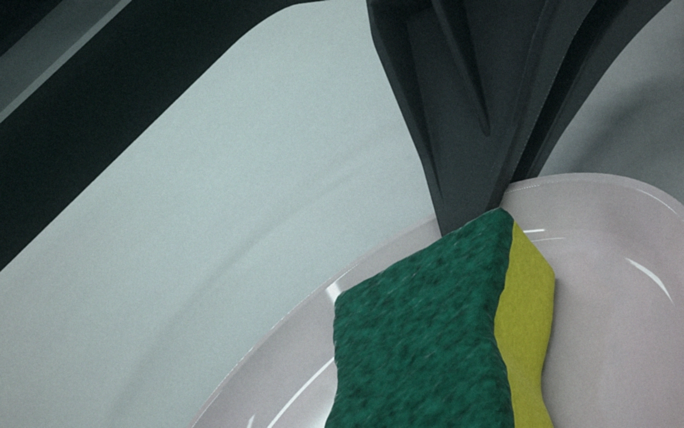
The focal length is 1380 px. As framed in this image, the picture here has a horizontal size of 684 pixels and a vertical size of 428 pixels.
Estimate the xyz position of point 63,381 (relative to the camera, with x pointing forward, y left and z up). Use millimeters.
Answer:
(561, 113, -68)

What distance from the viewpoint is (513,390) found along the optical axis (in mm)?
311

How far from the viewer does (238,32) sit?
3.349ft

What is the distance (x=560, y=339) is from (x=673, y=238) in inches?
1.53

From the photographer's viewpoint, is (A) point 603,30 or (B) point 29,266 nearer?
(A) point 603,30

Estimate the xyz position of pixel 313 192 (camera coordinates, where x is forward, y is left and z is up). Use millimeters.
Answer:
(550, 11, 8)

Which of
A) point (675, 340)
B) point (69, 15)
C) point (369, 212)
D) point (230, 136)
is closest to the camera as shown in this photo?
point (675, 340)

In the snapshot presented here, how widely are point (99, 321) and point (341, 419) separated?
27.2 centimetres

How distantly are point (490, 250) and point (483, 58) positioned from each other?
0.255 ft

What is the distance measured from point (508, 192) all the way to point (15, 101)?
0.630 m

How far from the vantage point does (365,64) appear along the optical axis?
2.052 feet

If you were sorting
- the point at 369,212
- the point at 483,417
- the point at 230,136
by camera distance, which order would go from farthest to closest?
the point at 230,136
the point at 369,212
the point at 483,417

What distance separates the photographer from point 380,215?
1.629 ft

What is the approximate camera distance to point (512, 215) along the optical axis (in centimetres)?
40.0

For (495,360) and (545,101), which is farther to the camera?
(545,101)

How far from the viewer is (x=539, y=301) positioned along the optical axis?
35.6 centimetres

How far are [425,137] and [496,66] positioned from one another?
0.031 m

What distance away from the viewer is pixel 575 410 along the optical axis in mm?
328

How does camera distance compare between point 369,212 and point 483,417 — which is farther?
point 369,212

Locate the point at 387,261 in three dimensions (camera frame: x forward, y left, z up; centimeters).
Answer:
(42.4, -1.4, -1.5)

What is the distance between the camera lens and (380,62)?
61.6cm

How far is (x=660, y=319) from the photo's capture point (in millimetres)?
333

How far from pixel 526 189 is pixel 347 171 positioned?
0.518 ft
